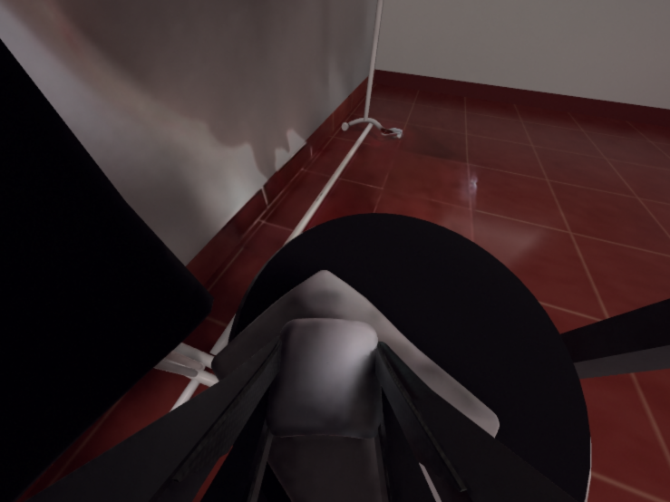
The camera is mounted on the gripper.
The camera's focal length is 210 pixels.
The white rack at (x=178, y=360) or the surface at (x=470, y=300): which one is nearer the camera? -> Should be the surface at (x=470, y=300).
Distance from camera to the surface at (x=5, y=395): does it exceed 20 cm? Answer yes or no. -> No
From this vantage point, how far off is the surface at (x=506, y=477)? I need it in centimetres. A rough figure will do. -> That's 3 cm.
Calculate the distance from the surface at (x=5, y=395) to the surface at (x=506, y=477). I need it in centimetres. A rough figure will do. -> Roughly 18 cm.
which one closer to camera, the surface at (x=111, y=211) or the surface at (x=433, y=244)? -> The surface at (x=111, y=211) is closer to the camera.
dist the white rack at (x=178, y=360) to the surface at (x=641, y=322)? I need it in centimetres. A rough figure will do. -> My estimate is 64 cm.
